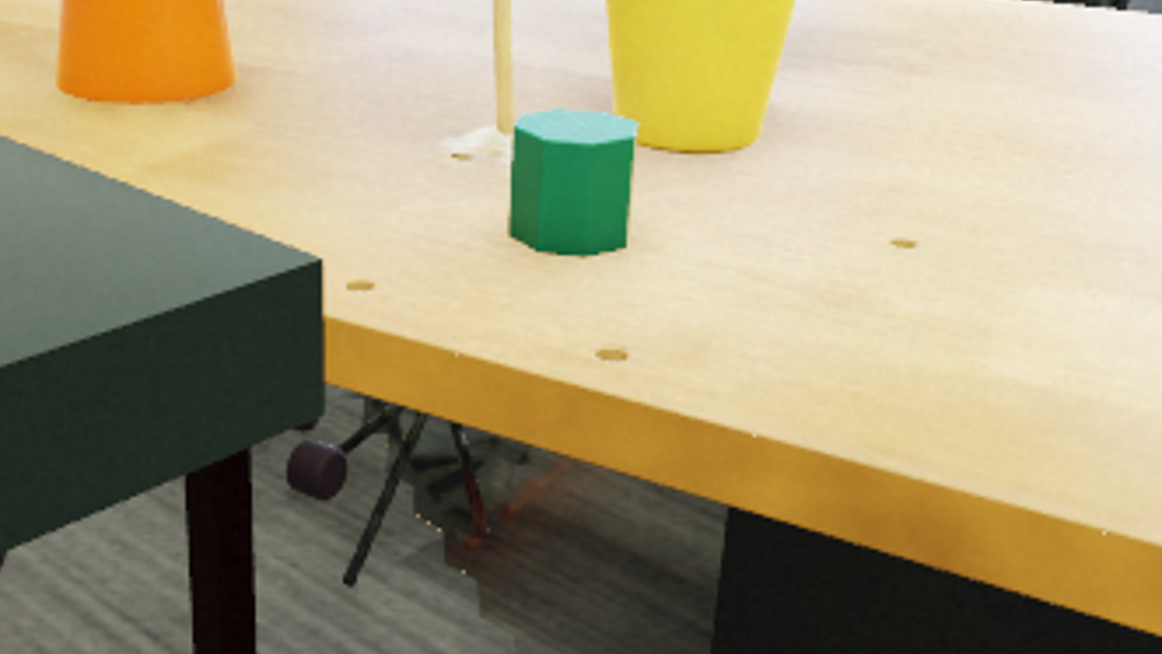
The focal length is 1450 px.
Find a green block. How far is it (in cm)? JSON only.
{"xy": [589, 201], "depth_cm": 43.1}
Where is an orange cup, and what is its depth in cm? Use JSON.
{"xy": [113, 1], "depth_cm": 58.2}
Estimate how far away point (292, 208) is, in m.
0.48
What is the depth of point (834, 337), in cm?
38.6
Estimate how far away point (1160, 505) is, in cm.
30.7
